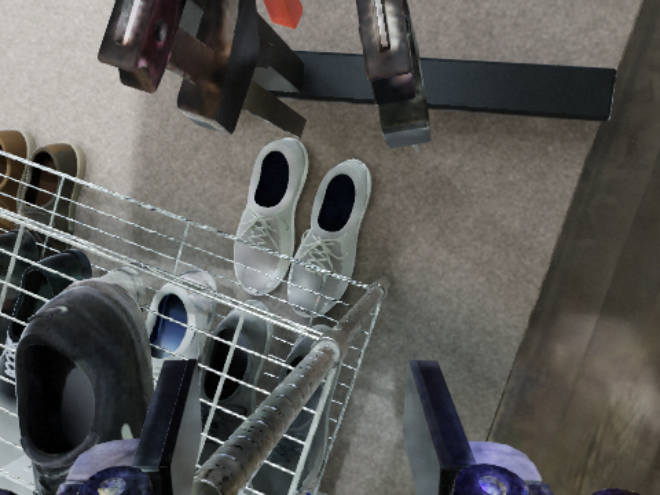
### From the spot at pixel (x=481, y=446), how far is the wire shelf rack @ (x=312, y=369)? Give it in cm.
34.8 centimeters.

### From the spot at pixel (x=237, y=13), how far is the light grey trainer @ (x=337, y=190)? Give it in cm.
80.7 centimeters.

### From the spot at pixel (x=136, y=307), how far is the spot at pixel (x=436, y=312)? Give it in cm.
65.1 centimeters.

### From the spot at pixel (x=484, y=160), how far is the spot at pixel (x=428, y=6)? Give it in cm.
27.6 centimeters.

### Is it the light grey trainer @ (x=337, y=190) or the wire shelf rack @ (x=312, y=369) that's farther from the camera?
The light grey trainer.

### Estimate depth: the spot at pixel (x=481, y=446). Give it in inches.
4.9 inches.

